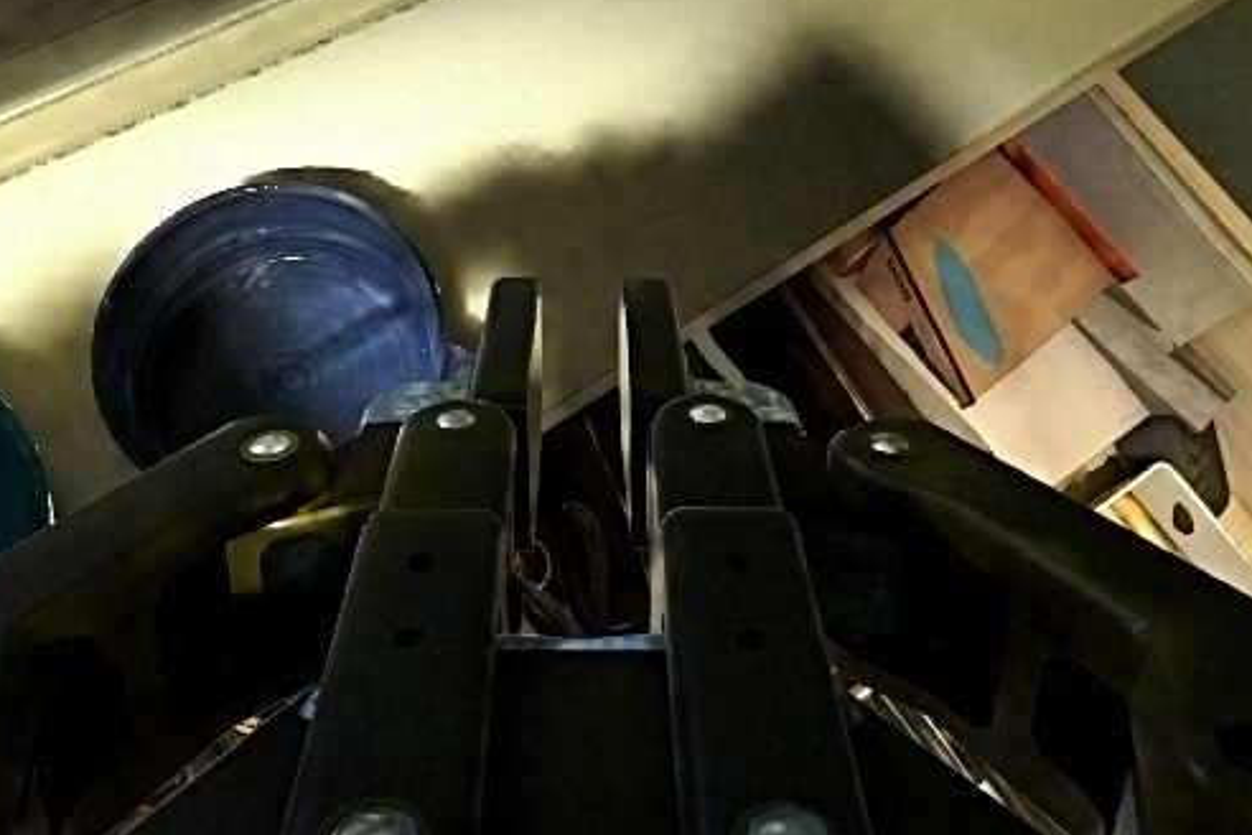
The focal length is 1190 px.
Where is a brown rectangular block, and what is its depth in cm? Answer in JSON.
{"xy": [991, 296], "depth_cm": 58.0}
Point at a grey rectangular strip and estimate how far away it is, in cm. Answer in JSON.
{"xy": [1176, 370], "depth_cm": 60.0}
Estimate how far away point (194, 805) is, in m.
0.083
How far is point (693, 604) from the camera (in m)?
0.093
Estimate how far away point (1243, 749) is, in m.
0.086
